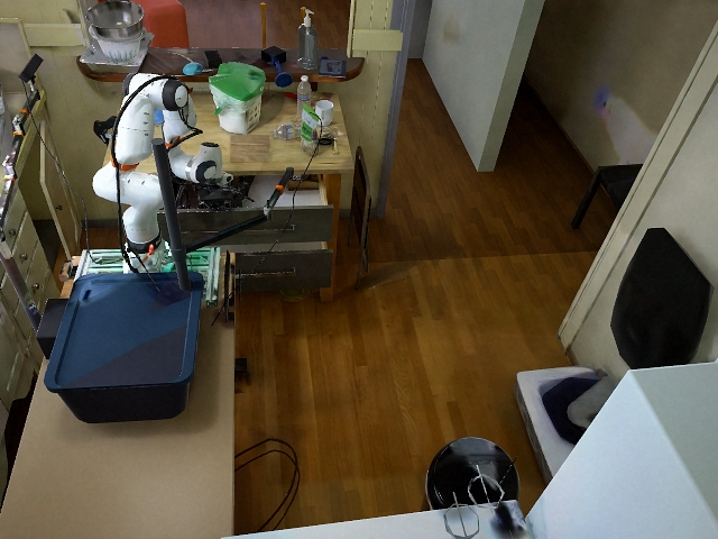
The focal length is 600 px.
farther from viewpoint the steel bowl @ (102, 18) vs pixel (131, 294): steel bowl @ (102, 18)
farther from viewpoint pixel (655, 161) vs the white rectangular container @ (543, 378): white rectangular container @ (543, 378)
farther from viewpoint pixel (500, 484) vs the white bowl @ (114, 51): white bowl @ (114, 51)
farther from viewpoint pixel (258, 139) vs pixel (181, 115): pixel (258, 139)
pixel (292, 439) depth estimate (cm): 268
